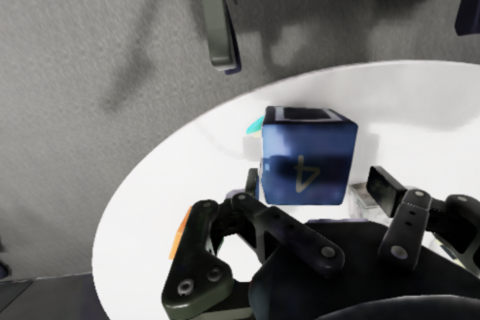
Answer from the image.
What's the minimum gripper opening that fits around the blue patterned cube located at 314,169?
=> About 7.6 centimetres
What depth would a depth sensor at the camera report for the blue patterned cube located at 314,169?
=> About 17.5 centimetres
